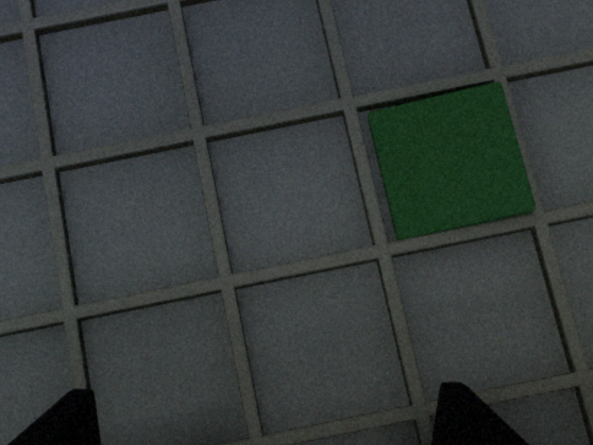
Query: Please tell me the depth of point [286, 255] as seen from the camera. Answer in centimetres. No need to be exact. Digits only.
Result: 16
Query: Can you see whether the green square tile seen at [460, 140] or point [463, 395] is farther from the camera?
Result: green square tile seen at [460, 140]
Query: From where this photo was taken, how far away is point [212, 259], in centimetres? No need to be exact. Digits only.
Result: 16
